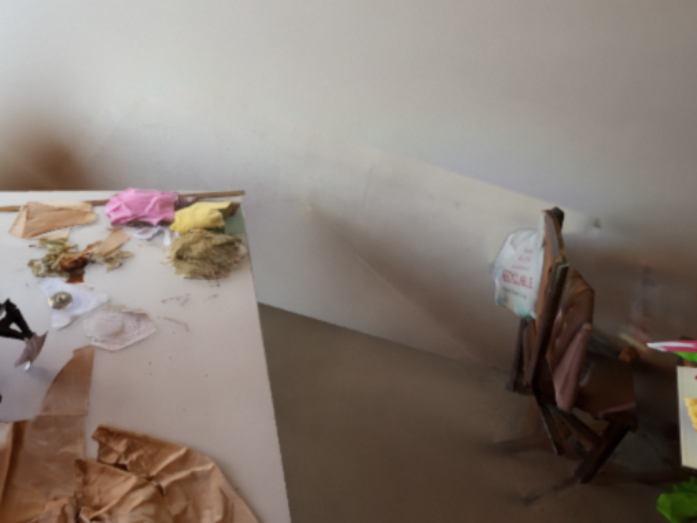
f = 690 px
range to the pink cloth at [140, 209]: 2.40 m
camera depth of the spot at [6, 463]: 1.65 m
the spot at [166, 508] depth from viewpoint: 1.61 m
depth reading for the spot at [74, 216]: 2.37 m
